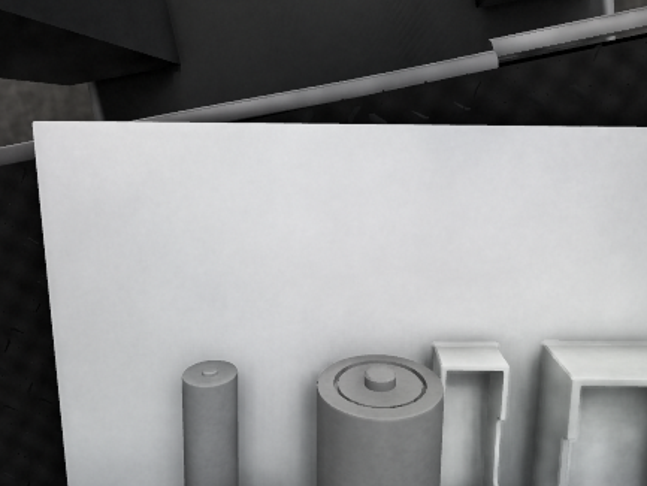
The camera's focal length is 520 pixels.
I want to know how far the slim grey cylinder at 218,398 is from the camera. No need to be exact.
14 cm.

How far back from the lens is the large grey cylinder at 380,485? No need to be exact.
12 cm, roughly.

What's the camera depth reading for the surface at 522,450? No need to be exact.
I'd say 16 cm.

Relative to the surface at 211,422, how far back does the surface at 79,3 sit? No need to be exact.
It's 26 cm farther away.

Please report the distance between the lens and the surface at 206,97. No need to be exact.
The depth is 63 cm.

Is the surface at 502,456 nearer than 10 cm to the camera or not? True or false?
False.

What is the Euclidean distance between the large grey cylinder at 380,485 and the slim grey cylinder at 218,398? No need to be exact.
Somewhere around 5 cm.

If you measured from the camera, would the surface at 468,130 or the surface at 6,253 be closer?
The surface at 468,130 sits closer.

